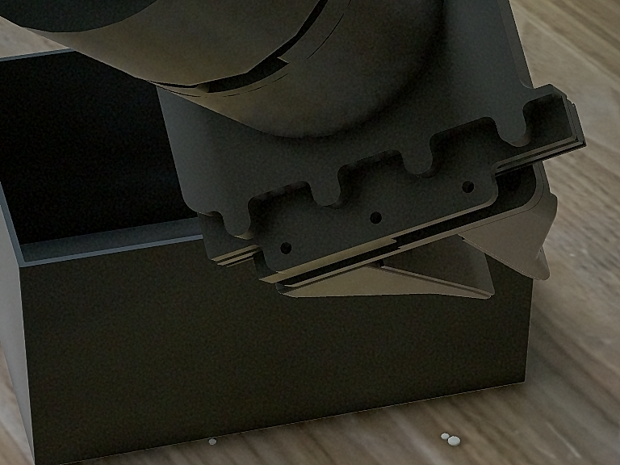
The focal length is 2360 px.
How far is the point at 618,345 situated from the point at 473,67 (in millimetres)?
326

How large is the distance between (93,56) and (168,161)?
40.4 centimetres

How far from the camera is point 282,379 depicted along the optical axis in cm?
72.7

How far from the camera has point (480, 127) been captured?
0.465 metres

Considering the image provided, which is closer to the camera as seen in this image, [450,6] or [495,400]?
[450,6]

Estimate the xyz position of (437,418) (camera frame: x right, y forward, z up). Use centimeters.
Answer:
(4.0, 74.3, -5.9)

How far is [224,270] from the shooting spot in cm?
69.6

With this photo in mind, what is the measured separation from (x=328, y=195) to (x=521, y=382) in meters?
0.299

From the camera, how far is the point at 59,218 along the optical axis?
31.75 inches

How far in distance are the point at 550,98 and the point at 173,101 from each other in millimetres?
79

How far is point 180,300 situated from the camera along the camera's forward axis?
69.8 cm

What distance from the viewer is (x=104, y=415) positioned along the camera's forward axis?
2.349 ft

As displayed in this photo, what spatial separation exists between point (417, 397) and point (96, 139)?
14.2 centimetres

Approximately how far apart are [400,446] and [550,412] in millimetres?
51

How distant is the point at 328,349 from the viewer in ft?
2.380

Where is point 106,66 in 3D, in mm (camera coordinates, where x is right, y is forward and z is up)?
(-67, 776, 55)

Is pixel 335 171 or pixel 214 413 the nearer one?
pixel 335 171

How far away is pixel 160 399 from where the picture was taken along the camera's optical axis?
2.357 feet

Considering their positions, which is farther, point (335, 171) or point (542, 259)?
point (542, 259)

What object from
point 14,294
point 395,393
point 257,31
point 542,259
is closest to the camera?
point 257,31

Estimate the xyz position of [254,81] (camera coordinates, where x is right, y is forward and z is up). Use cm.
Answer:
(-1.0, 42.5, 2.7)

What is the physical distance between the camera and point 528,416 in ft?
2.441

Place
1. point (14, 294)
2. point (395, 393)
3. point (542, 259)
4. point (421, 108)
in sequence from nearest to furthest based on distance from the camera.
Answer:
point (421, 108) < point (542, 259) < point (14, 294) < point (395, 393)
